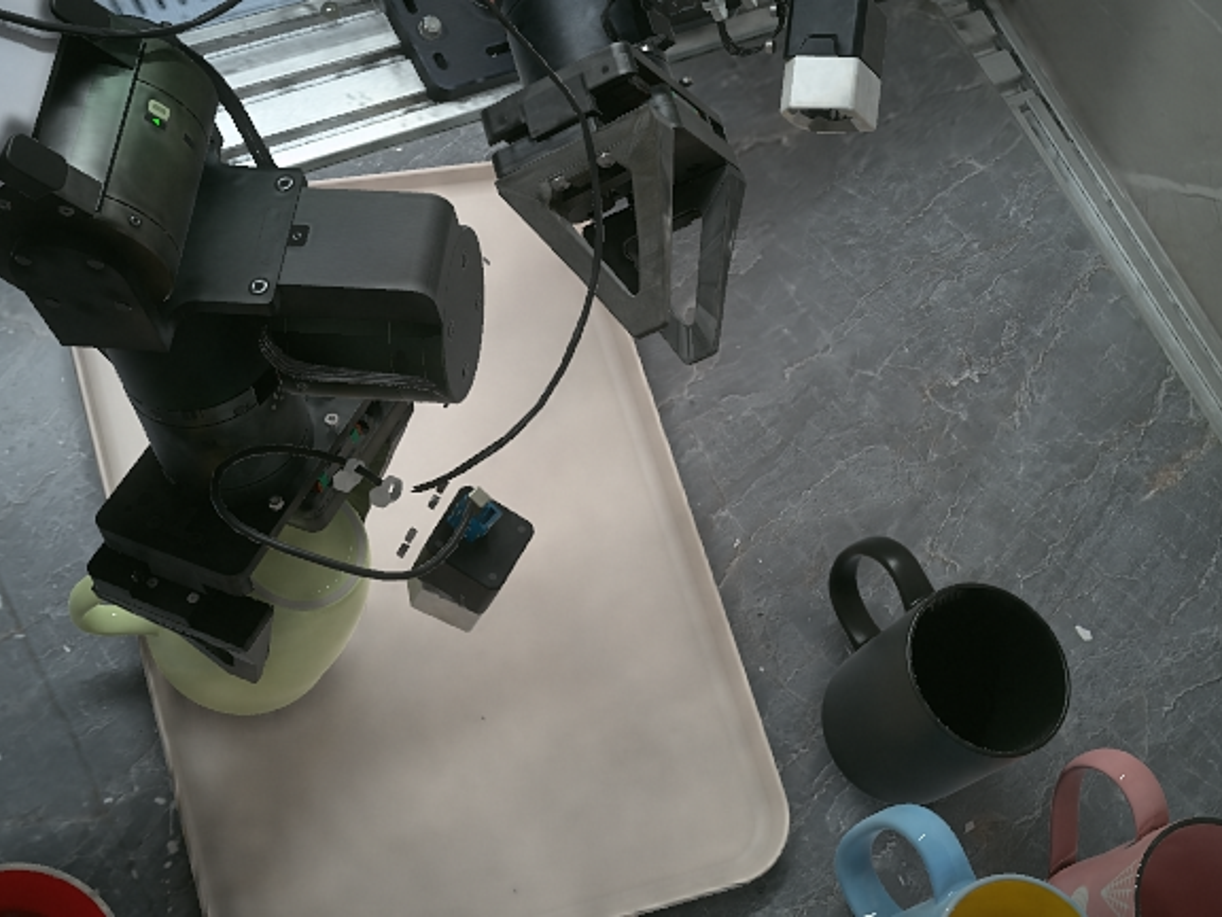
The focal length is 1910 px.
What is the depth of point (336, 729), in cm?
84.5
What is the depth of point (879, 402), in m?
1.011
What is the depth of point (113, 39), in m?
0.556
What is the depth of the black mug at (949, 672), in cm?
91.8
